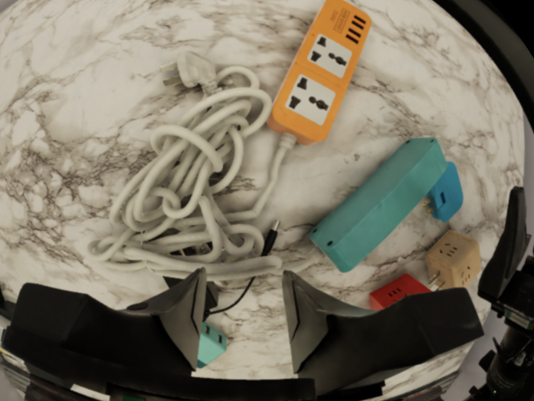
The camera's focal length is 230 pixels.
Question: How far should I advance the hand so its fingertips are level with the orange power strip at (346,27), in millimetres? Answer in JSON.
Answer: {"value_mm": 147}

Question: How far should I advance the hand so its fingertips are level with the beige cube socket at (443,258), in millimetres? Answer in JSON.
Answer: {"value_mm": 36}

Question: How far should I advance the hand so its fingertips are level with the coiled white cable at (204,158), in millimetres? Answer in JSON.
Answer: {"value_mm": 76}

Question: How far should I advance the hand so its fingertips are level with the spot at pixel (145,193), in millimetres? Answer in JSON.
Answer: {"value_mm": 39}

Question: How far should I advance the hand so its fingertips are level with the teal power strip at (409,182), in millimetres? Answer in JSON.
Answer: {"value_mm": 60}

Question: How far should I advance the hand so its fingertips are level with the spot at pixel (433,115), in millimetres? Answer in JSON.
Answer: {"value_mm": 152}

